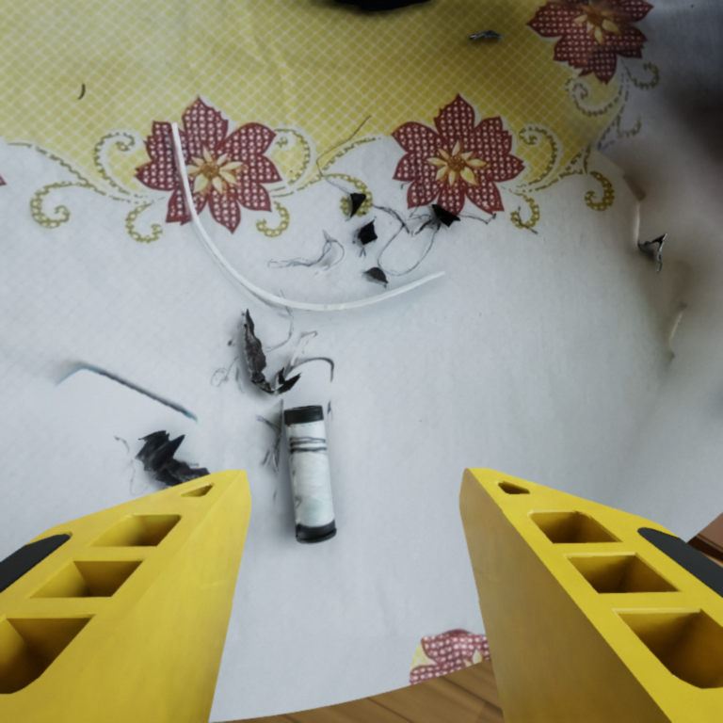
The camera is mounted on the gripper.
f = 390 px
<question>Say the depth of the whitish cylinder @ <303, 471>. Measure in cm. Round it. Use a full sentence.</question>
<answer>The distance between the camera and the whitish cylinder @ <303, 471> comes out to 17 centimeters.</answer>
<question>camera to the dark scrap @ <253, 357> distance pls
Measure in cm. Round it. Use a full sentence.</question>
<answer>The distance between the camera and the dark scrap @ <253, 357> comes out to 19 centimeters.</answer>
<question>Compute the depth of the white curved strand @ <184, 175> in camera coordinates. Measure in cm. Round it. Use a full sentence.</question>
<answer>In camera coordinates, the white curved strand @ <184, 175> has a depth of 19 centimeters.</answer>
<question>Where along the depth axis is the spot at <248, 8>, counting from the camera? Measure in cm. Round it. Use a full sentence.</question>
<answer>In camera coordinates, the spot at <248, 8> has a depth of 20 centimeters.</answer>
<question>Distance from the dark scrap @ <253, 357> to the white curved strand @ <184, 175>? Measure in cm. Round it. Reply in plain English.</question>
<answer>Straight-line distance, the white curved strand @ <184, 175> to the dark scrap @ <253, 357>: 10 centimeters.</answer>
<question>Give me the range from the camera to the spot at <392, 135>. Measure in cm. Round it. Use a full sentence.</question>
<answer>Seen from the camera, the spot at <392, 135> lies at a depth of 20 centimeters.</answer>
